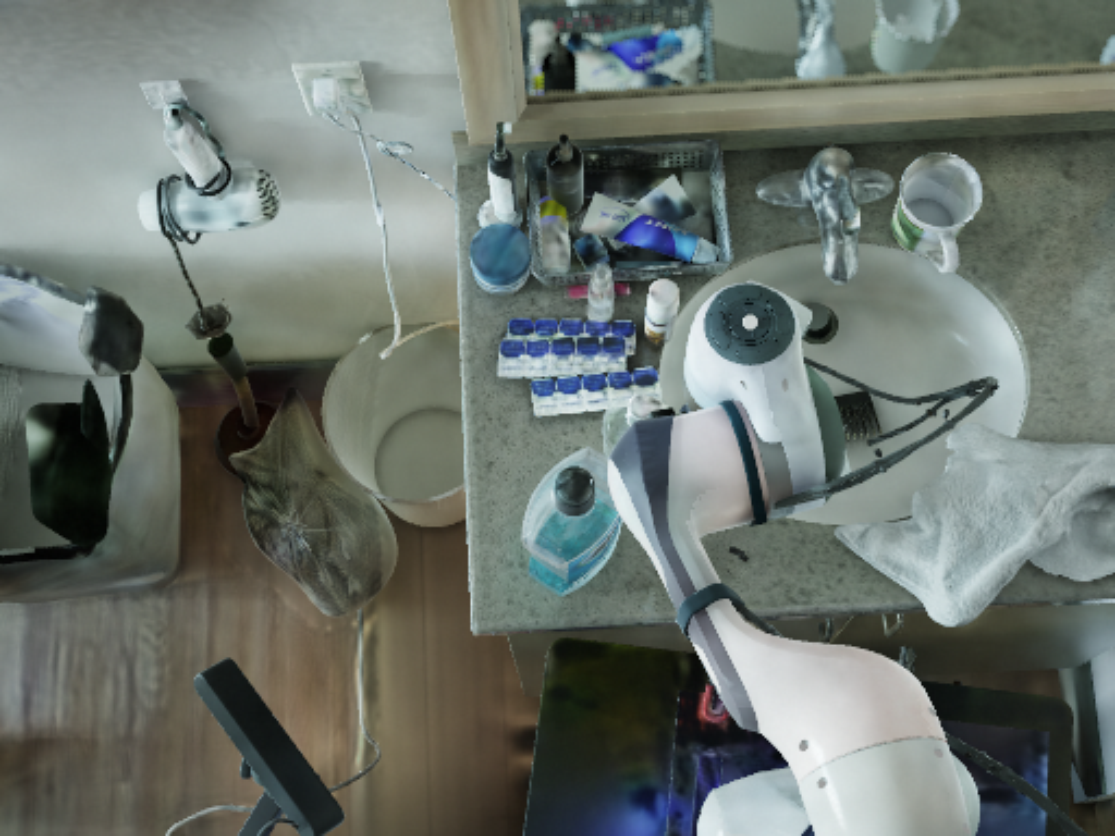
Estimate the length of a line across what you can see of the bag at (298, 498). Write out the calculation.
Actual span ≈ 30.3 cm
Endpoints: (259, 443), (372, 600)
Span in the image = √((372 − 259)² + (600 − 443)²) = 193 px
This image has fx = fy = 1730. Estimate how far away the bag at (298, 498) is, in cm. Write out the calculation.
Depth = focal length × actual span / span in the image = 1730 × 30.3 / 193 = 271.6 cm
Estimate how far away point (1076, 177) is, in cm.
203.6
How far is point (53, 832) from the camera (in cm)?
271.8
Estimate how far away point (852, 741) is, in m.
1.19
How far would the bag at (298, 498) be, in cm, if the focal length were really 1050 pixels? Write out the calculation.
Depth = focal length × actual span / span in the image = 1050 × 30.3 / 193 = 164.8 cm
